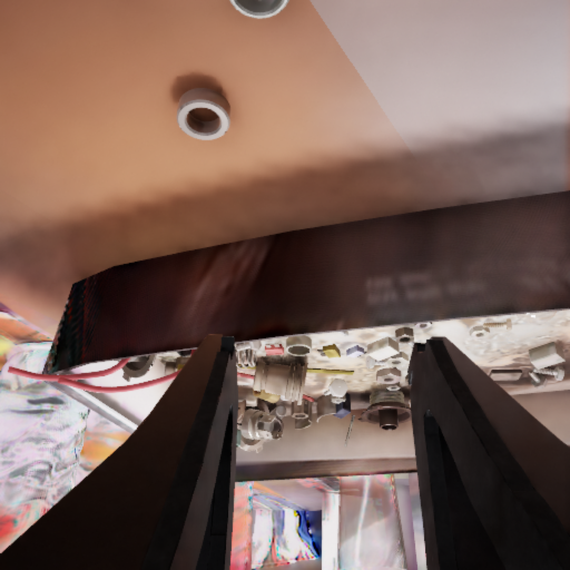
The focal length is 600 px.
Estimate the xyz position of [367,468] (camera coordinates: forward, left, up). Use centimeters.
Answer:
(46.5, -6.5, -14.3)

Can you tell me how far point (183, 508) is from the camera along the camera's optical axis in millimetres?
60

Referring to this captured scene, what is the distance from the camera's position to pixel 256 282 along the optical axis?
10.88 inches

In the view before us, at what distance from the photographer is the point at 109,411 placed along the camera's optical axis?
13.46 inches

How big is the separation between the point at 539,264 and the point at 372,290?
0.224ft

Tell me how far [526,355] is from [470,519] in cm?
33.1

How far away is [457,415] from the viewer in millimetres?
81

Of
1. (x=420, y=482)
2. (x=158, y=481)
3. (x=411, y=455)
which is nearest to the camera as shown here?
(x=158, y=481)

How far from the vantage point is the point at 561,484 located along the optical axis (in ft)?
0.21

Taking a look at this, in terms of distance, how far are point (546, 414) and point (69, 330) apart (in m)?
0.34

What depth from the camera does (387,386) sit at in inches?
17.14

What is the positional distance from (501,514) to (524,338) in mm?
336

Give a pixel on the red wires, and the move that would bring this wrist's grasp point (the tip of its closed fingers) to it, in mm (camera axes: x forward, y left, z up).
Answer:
[62,380], offset (167, 110, -31)

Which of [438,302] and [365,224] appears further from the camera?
[365,224]

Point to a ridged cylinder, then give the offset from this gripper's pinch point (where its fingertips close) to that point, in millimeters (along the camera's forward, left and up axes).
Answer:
(291, 383), offset (284, 3, -52)

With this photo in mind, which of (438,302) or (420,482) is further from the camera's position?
(438,302)

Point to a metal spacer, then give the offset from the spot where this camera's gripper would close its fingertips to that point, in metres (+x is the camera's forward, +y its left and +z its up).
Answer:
(222, 109), offset (0.105, 0.030, 0.076)

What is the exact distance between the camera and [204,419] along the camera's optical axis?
0.08 meters

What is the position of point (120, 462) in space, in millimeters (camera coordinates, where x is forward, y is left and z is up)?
(68, 19, -20)

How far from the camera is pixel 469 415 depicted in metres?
0.08
